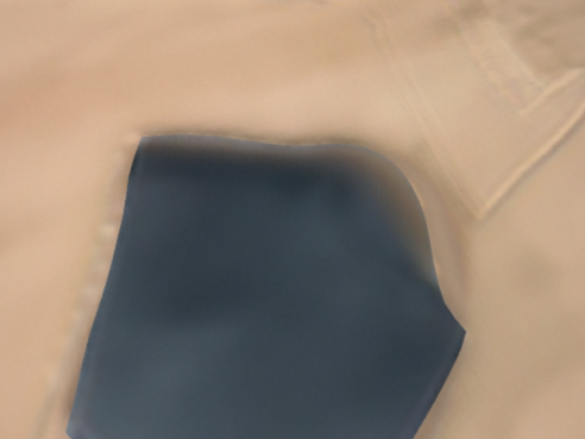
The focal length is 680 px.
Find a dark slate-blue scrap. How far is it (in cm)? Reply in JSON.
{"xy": [222, 327], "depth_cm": 13.4}
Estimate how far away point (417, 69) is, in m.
0.175
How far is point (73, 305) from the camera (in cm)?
13.9
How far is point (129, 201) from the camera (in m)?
0.148
